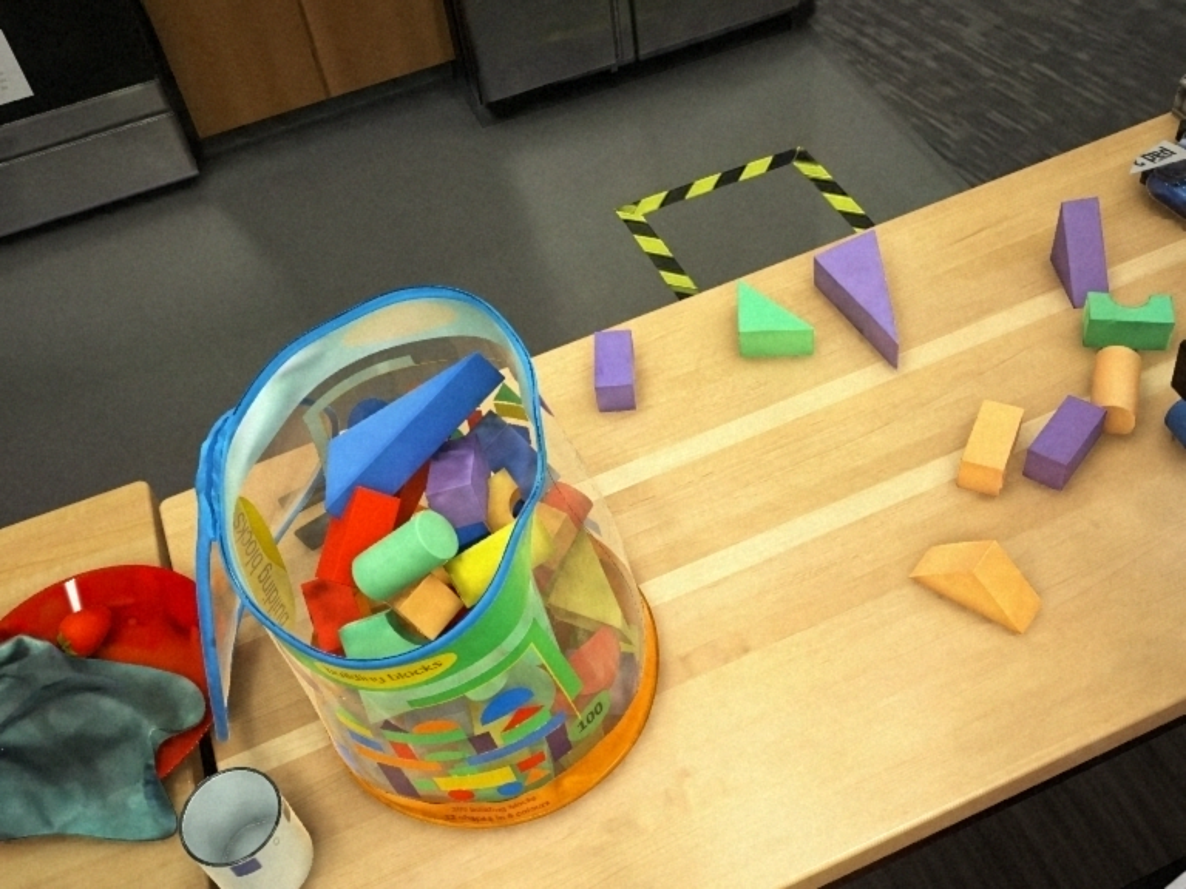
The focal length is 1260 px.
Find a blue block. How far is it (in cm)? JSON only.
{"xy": [383, 440], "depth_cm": 94.8}
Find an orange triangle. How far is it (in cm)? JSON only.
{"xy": [978, 565], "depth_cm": 101.4}
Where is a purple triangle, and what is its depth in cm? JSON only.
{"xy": [1083, 223], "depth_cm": 124.4}
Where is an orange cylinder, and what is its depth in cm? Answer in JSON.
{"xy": [1121, 391], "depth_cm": 112.9}
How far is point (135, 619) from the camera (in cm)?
114.8
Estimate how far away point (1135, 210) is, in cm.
133.2
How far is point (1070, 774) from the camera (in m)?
1.05
